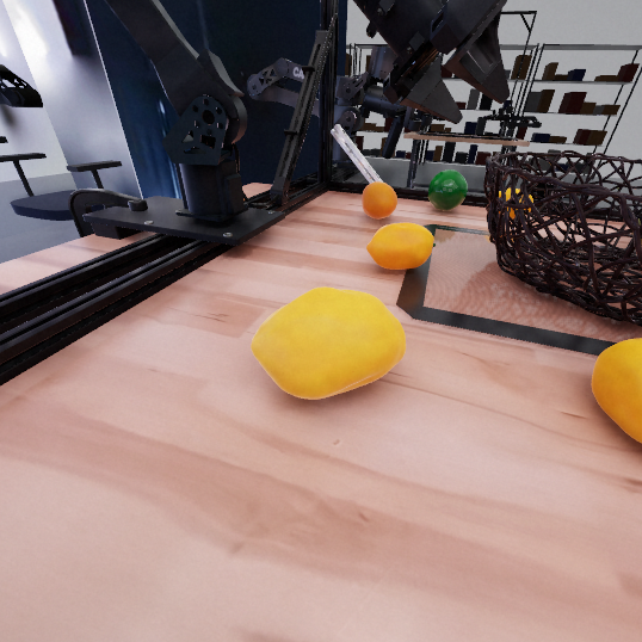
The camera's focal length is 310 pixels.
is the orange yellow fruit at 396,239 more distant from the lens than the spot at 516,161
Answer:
no
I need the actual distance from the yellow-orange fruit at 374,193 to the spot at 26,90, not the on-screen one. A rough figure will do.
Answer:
The vector from the yellow-orange fruit at 374,193 to the spot at 26,90 has a length of 124 cm.
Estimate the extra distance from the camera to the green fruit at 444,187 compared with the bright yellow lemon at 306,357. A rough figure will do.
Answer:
Measured from the camera, the green fruit at 444,187 sits behind the bright yellow lemon at 306,357 by 37 cm.
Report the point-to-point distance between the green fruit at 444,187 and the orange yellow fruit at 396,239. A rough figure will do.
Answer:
The distance of the green fruit at 444,187 from the orange yellow fruit at 396,239 is about 30 cm.
